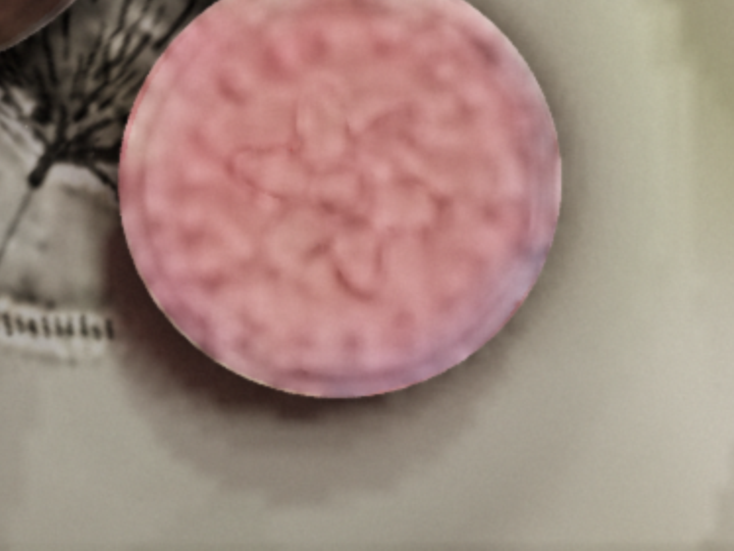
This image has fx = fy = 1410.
- What gripper opening do I need for the pink round disc at [358, 167]? Round it. Answer in a sentence.
- Side to side, the width of the pink round disc at [358, 167] is about 0.05m.
